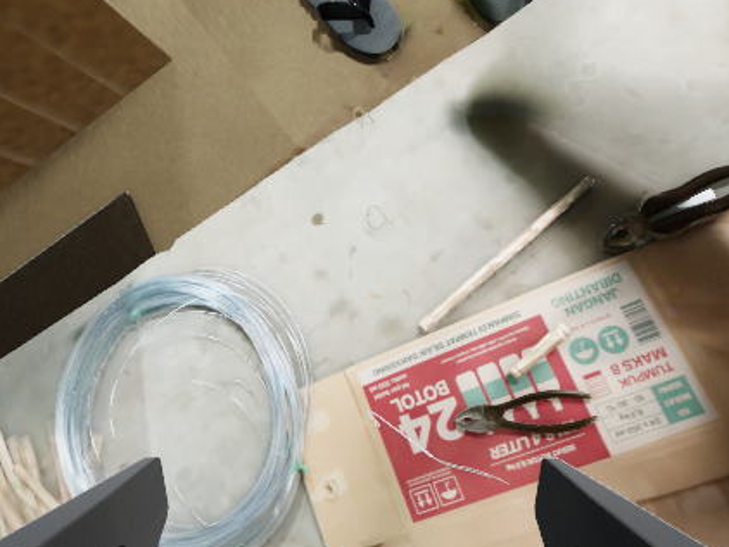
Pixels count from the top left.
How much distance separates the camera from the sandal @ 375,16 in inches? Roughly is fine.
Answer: 31 inches
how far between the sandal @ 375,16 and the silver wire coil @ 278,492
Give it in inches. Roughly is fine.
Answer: 32 inches
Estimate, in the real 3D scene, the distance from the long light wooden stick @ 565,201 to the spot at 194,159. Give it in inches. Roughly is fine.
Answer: 28 inches
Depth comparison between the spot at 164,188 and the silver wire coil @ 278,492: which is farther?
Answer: The spot at 164,188
